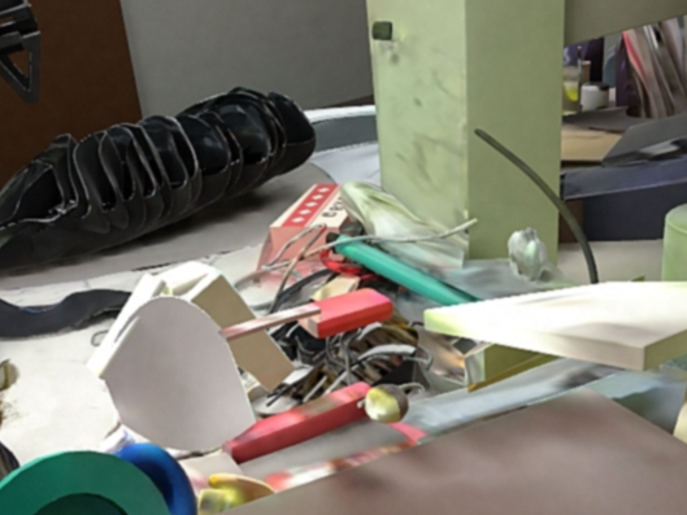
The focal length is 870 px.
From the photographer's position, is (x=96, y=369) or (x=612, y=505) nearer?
(x=612, y=505)

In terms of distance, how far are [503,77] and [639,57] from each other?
0.598 meters

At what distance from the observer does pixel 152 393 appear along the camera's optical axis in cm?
54.5

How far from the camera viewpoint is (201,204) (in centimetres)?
112.3

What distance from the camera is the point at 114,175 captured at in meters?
1.038

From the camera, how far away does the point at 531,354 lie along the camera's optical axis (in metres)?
0.482

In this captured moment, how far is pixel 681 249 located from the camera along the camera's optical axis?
2.002 ft

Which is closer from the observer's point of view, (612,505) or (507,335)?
(612,505)

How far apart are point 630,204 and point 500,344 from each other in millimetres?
573

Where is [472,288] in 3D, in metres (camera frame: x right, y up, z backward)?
(0.117, -0.029, -0.810)

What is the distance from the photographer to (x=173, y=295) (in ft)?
1.761

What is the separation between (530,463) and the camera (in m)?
0.350

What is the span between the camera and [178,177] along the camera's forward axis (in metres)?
1.086

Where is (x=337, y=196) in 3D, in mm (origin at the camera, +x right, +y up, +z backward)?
(-9, 75, -1068)

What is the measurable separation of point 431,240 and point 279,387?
0.205 m

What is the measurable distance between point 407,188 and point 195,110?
0.418 m
